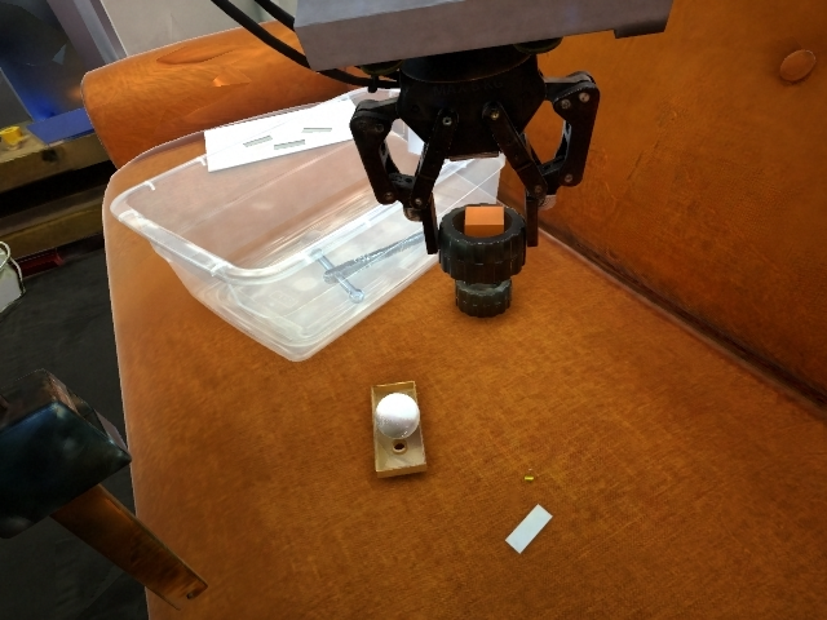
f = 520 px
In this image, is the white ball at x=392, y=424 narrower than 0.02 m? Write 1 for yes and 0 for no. 0
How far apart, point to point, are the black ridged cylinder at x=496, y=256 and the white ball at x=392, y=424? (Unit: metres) about 0.16 m
